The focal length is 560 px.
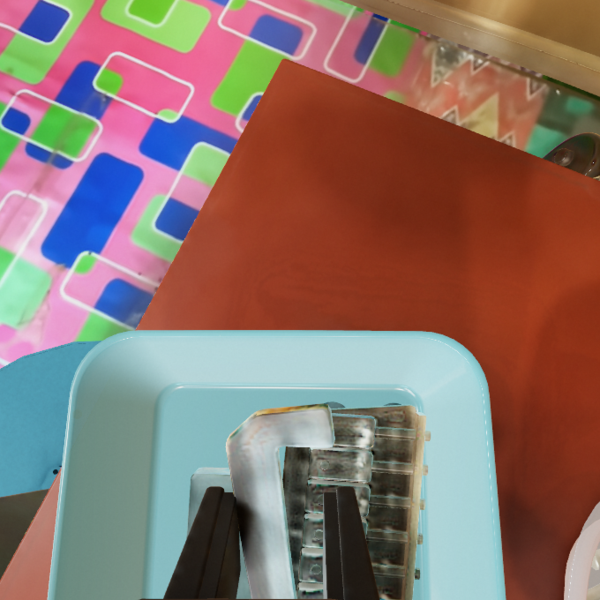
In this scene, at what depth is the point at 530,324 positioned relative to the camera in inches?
8.14

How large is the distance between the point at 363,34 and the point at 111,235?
0.70m

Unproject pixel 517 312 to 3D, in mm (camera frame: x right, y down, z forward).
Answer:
(81, 5, 208)

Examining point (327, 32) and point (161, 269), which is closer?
point (161, 269)

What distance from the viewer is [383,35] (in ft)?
4.04

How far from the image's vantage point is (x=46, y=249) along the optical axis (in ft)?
3.65

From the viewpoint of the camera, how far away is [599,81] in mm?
1150

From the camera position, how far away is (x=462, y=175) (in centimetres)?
22.2

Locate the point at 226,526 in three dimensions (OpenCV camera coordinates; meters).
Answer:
(-0.015, 0.047, 0.119)

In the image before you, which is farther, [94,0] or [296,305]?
[94,0]

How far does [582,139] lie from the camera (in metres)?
0.71

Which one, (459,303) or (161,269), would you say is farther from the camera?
(161,269)

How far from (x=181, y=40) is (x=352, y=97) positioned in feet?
3.75

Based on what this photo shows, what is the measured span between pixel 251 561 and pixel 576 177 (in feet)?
0.61

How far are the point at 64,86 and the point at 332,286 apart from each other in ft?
3.93

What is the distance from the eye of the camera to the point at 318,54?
1220mm

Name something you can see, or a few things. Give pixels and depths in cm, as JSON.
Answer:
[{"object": "grey l-shaped bar", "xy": [243, 451], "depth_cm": 12.4}]

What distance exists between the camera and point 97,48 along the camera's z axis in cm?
122.0
